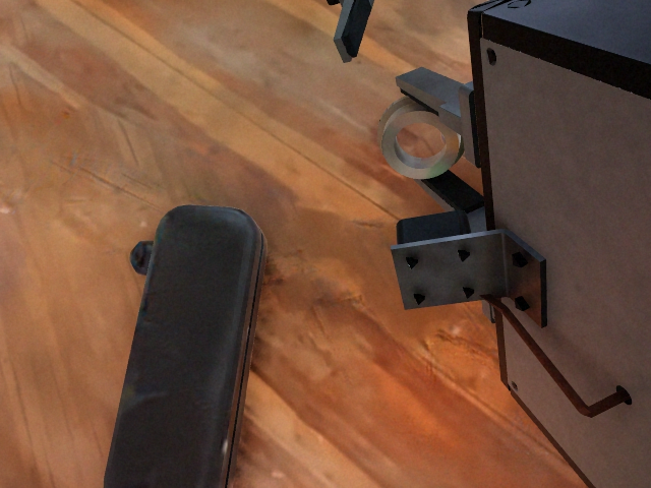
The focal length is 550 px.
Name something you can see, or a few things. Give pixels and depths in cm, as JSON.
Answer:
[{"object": "black case", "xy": [176, 415], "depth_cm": 36.9}, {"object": "metal ring", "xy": [389, 120], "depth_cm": 24.6}]

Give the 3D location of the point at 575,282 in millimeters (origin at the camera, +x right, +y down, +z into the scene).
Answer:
(65, 10, 144)

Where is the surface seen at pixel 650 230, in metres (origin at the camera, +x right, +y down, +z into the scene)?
(0.065, -0.003, 0.110)

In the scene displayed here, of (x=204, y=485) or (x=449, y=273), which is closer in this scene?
(x=449, y=273)

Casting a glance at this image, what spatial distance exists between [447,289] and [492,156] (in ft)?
0.155

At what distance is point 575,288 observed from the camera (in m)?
0.145

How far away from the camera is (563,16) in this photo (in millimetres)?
120

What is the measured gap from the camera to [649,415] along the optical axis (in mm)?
136

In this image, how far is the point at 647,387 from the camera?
0.435ft

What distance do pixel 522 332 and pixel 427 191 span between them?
0.110 metres

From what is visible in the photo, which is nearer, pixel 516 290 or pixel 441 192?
pixel 516 290

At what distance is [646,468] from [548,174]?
0.084 meters

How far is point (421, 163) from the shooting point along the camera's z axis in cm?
25.6

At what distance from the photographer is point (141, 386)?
1.242ft

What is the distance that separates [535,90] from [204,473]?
319 millimetres

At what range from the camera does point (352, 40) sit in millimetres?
266

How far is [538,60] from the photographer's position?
121 mm

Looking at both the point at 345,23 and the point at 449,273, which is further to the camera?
the point at 345,23
